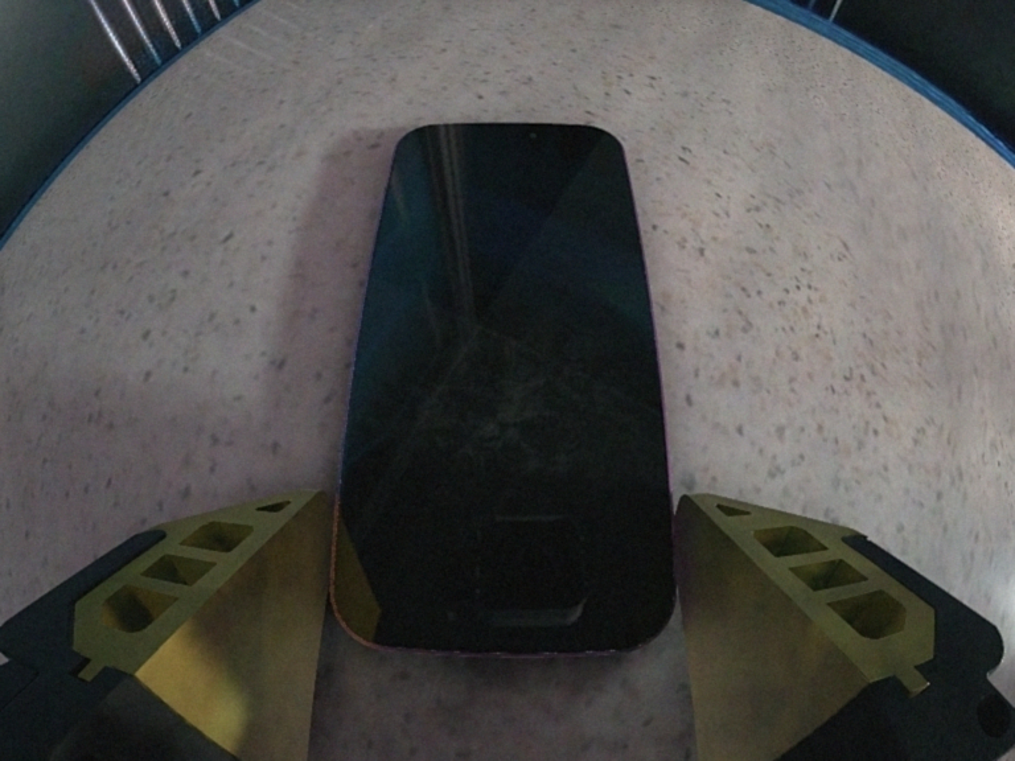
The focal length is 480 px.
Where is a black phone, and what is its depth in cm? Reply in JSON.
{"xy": [513, 292], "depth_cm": 11.3}
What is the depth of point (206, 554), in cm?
6.2
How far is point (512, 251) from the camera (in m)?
0.118
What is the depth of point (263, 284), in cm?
12.6
